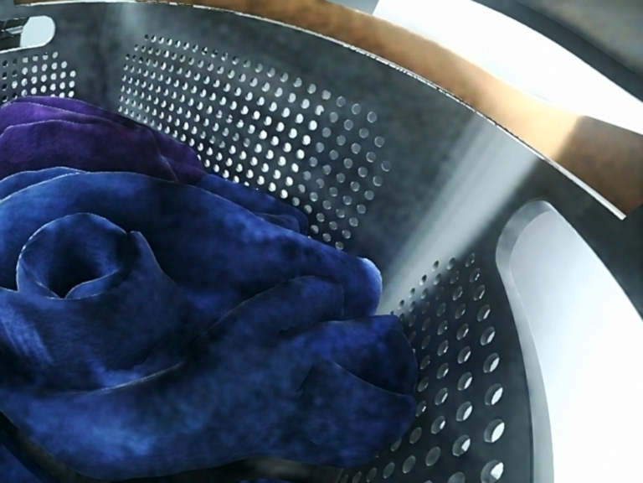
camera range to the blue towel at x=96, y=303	5.2 cm.
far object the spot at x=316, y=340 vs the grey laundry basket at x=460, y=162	The grey laundry basket at x=460, y=162.
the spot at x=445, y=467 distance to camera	4.9 cm.
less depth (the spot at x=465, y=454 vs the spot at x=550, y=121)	The spot at x=465, y=454.
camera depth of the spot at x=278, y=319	8.4 cm.
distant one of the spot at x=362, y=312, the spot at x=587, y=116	The spot at x=362, y=312.
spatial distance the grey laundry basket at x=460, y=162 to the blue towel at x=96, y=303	15.8 cm.
